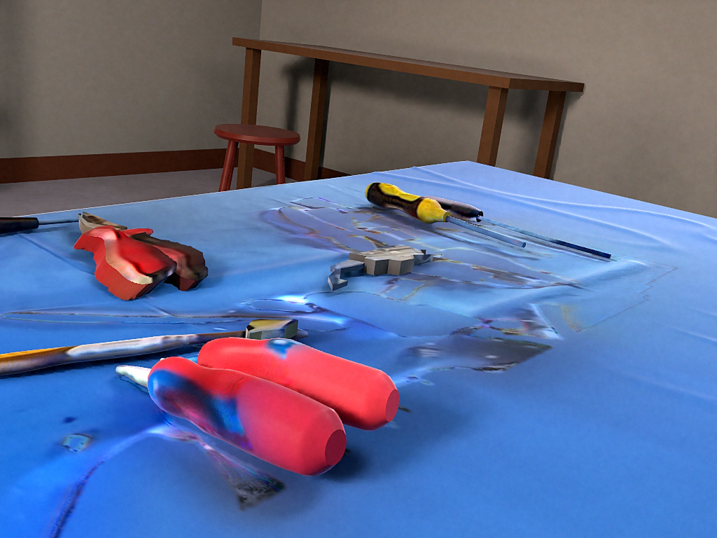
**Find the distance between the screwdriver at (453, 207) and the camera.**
about 0.798 m

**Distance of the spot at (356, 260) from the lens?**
about 0.597 m

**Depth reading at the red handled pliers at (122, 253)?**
about 0.516 m

